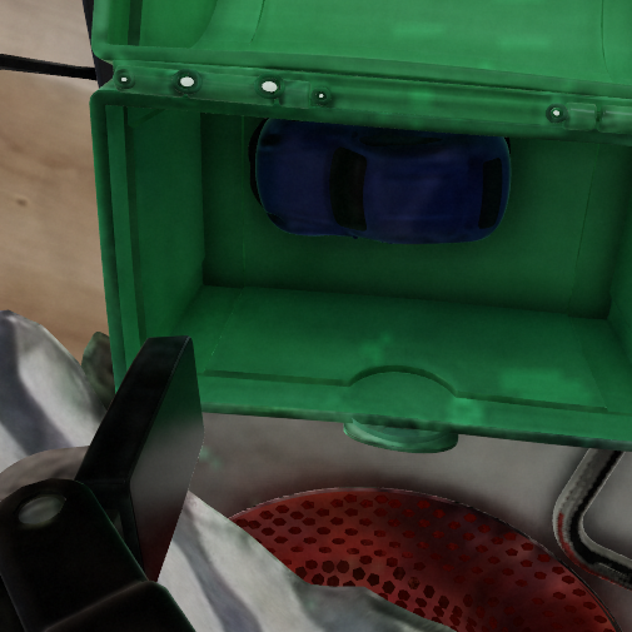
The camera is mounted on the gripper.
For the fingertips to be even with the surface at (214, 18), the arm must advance 8 centimeters.
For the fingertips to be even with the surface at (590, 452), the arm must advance 9 centimeters.
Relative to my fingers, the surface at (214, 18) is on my left.
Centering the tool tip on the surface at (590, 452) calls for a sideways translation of 6 centimeters right.
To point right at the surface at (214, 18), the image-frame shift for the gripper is up.
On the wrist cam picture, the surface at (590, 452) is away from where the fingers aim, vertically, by 10 centimeters down.
